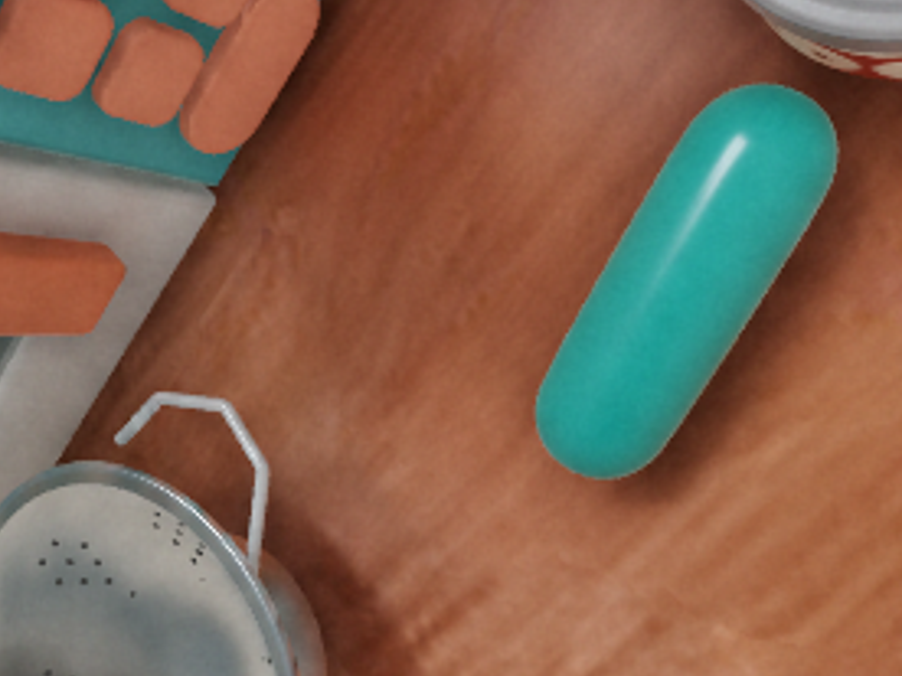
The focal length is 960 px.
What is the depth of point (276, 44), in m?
0.200
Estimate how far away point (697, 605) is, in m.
0.182
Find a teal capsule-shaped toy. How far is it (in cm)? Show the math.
Location: (776, 171)
Endpoints: (566, 466), (800, 92)
Apparent size = sqrt((800 - 566)^2 + (466 - 92)^2) = 441 px
Real size ≈ 6.9 cm
Distance = focal length * real size / apparent size = 960 * 6.9 / 441 = 15.0 cm
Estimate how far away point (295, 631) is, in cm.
22.3
